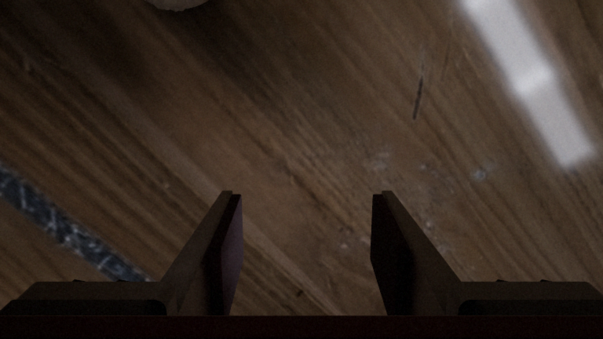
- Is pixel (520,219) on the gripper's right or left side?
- Right.
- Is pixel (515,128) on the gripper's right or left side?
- Right.
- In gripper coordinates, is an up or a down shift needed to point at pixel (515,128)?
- Up.
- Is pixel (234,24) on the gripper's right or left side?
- Left.
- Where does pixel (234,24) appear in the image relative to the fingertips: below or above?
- Above.
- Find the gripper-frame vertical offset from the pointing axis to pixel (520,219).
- 3.8 cm down.
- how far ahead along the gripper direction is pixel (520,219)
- 10.2 cm.
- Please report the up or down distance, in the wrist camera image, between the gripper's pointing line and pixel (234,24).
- 6.6 cm up.
